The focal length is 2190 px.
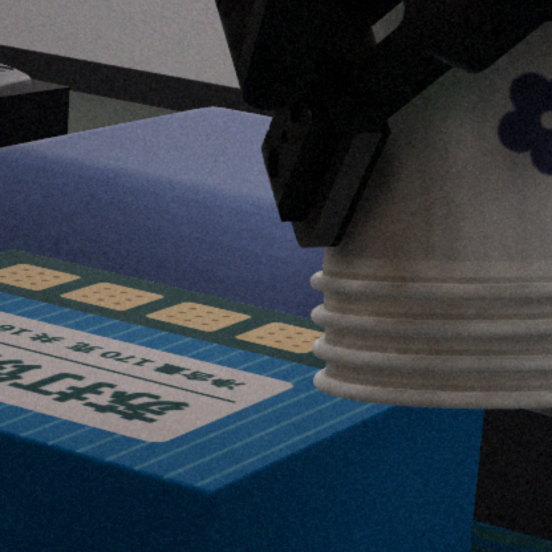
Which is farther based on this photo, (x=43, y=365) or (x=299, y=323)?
(x=299, y=323)

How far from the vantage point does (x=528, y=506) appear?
0.75 meters

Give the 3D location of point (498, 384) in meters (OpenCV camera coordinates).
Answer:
(0.041, 0.020, 0.401)

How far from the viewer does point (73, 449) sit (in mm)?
492

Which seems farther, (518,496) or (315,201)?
(518,496)

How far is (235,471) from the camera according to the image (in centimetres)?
48.5

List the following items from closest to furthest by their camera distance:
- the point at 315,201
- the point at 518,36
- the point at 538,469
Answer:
the point at 518,36, the point at 315,201, the point at 538,469

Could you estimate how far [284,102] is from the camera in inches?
14.79

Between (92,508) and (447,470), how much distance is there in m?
0.12

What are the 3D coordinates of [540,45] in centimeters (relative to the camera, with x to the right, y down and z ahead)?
(4.8, -4.2, 40.0)

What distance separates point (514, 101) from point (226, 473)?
0.413 feet

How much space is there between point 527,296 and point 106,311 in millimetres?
226

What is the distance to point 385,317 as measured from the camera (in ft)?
1.34

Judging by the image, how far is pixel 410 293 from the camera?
0.40 metres

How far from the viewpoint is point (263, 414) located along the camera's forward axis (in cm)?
52.5

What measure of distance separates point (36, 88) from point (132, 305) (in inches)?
20.46

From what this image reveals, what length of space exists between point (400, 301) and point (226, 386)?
0.14 metres

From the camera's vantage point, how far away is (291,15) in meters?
0.36

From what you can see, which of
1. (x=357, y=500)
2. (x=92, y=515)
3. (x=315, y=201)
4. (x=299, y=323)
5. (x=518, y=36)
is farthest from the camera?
(x=299, y=323)

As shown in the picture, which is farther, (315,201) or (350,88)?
(315,201)

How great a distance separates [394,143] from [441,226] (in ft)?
0.06

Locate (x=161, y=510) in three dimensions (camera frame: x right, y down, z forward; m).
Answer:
(-0.025, 0.051, 0.480)

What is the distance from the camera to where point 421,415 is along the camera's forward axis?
554mm
